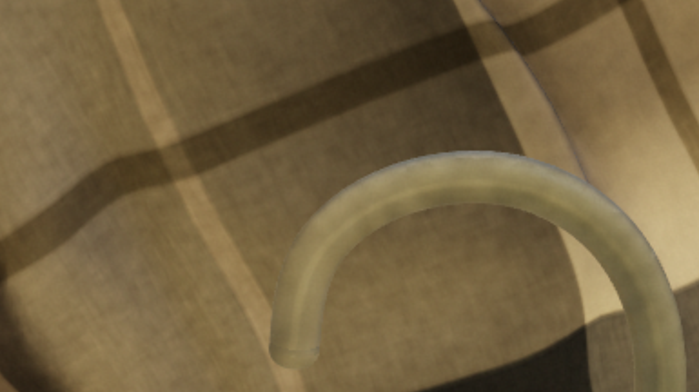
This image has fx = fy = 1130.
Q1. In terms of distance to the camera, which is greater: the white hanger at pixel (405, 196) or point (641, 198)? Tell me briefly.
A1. I think point (641, 198).

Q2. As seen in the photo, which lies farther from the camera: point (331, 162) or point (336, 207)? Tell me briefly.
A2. It would be point (331, 162).

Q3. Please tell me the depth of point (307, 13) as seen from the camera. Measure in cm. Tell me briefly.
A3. 25.8cm or so.

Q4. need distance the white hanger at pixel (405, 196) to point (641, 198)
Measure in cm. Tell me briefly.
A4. It comes to 16.0cm.

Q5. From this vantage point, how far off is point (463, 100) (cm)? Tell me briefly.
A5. That's 26.9cm.

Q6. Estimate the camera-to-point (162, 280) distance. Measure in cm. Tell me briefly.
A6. 28.2cm, roughly.

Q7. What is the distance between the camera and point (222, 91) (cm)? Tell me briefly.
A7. The camera is 26.1cm from point (222, 91).

